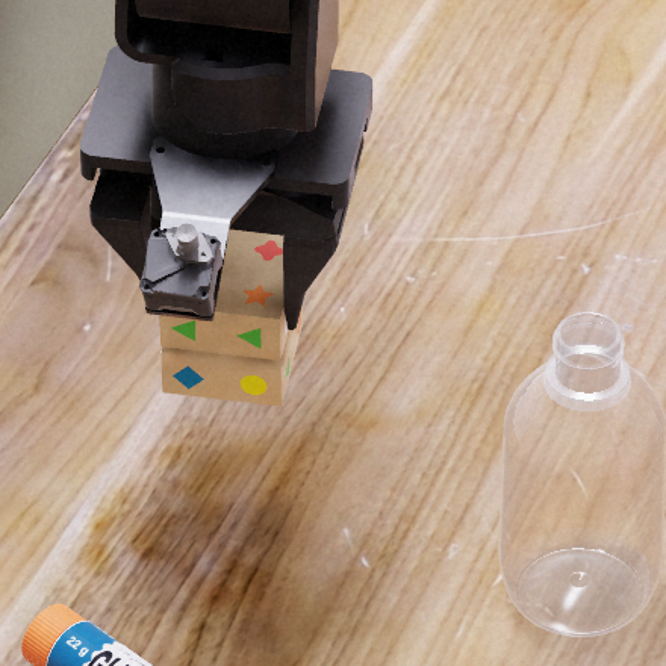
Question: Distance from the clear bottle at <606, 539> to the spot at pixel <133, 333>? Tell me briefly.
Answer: Best guess: 0.27 m.

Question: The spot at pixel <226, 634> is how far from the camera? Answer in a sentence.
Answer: It's about 2.15 m away.

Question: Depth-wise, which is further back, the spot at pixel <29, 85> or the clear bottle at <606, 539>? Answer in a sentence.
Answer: The spot at pixel <29, 85> is further away.

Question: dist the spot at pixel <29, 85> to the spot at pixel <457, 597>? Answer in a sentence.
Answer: They're about 1.37 m apart.

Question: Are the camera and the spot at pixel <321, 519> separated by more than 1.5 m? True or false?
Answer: true

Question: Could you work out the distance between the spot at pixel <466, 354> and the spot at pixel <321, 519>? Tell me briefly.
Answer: Just about 0.11 m.

